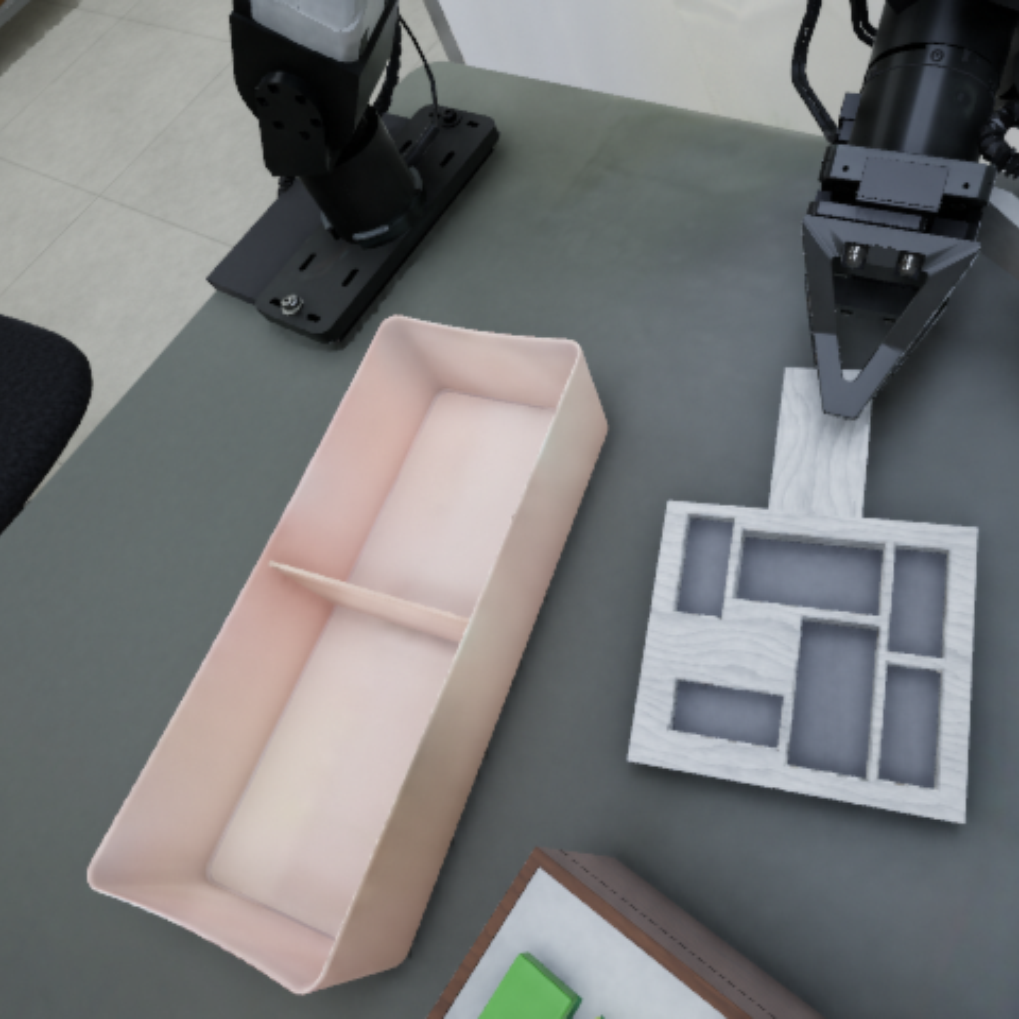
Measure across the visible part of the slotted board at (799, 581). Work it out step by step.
True size ≈ 13.2 cm
Edge pixels: (658, 560), (974, 609)
Apparent size = √((974 - 658)² + (609 - 560)²) = 320 px
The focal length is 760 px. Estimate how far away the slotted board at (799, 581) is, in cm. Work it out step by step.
Distance from the camera = focal length · true size / apparent size = 760 · 13.2 / 320 = 31.4 cm
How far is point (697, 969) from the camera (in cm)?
21.2
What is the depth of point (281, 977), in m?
0.266
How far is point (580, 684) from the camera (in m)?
0.358
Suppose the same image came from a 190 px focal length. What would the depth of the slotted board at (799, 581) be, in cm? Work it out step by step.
Distance from the camera = focal length · true size / apparent size = 190 · 13.2 / 320 = 7.8 cm
